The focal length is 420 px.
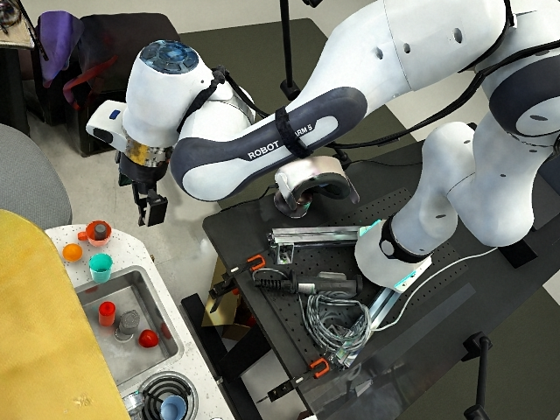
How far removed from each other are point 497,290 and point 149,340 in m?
0.960

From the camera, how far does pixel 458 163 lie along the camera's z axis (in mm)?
753

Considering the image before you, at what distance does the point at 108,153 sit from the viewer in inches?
71.46

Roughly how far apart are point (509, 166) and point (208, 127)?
45.3cm

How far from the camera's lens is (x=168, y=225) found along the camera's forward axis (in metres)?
1.734

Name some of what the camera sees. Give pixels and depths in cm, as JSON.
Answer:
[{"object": "teal cup", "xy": [96, 265], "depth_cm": 97.0}, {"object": "headset", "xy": [300, 179], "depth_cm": 95.9}, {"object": "coiled grey cable", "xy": [310, 301], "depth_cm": 94.9}, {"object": "dark grey cylindrical handle", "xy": [297, 284], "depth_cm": 93.7}, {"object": "blue cup", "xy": [174, 405], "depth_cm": 87.4}, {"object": "red-orange cup", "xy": [83, 234], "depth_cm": 98.2}]

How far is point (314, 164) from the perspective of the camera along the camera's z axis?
990 mm

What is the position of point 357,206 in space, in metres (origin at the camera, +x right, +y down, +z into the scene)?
(0.220, -0.011, 1.192)

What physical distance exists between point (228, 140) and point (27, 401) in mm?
371

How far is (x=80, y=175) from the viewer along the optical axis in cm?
171.6

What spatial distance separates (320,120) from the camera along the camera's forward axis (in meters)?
0.467

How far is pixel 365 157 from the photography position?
236.6cm

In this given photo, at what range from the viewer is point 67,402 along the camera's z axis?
48.0cm

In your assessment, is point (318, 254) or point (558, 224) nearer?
point (318, 254)

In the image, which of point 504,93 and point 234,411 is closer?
point 504,93

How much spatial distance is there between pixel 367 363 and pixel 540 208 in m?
0.802

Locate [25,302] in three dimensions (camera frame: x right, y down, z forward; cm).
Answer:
(-31.4, 11.4, 51.9)

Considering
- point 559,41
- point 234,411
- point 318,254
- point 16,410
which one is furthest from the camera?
point 234,411
